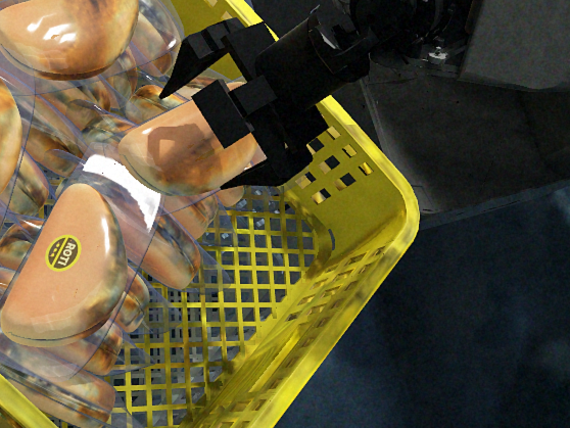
Query: What does the bagged bun at 92,247 measure across?
1. 8.7 cm
2. 5.8 cm
Result: 1. 8.7 cm
Query: how far the bagged bun at 92,247 from the yellow plastic crate at 268,366
1. 46.9 cm
2. 21.9 cm
3. 100.4 cm
4. 214.9 cm
Result: 2. 21.9 cm
Query: between the yellow plastic crate at 268,366 and the bagged bun at 92,247 which is further from camera
1. the bagged bun
2. the yellow plastic crate
Result: 2. the yellow plastic crate
